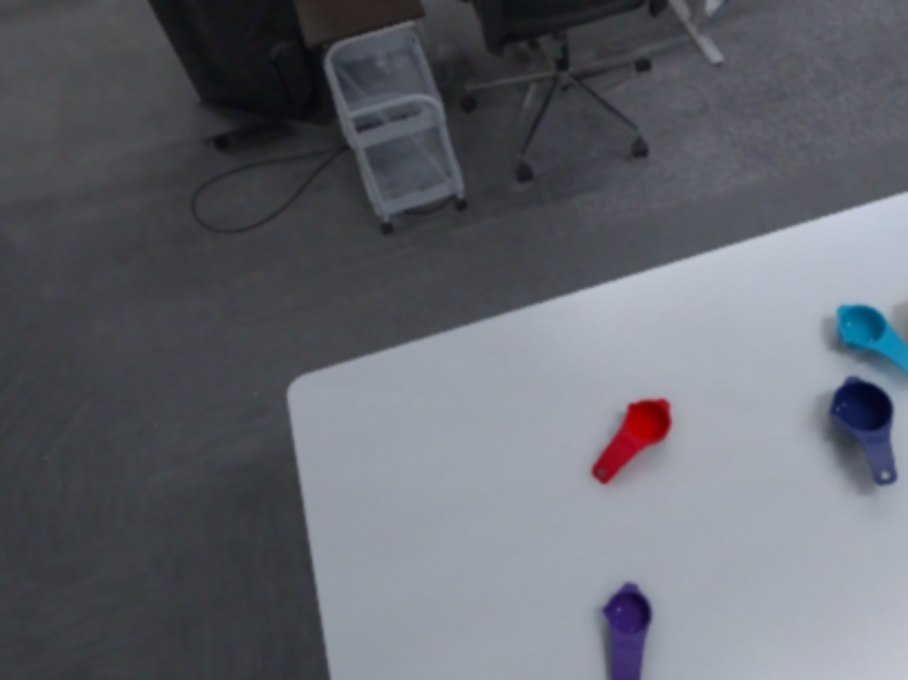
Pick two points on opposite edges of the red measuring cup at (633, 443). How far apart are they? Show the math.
Real span ≈ 11.3 cm
Edge pixels: (617, 472), (659, 399)
Span in pixels = sqrt((659 - 617)^2 + (472 - 399)^2) = 84 px
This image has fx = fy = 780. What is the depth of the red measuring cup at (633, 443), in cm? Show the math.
Depth = focal length * real span / span in pixels = 780 * 11.3 / 84 = 104.9 cm
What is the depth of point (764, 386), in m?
1.083
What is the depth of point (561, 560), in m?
0.984
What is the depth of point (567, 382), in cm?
111.5
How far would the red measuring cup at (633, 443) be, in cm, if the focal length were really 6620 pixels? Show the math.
Depth = focal length * real span / span in pixels = 6620 * 11.3 / 84 = 890.5 cm
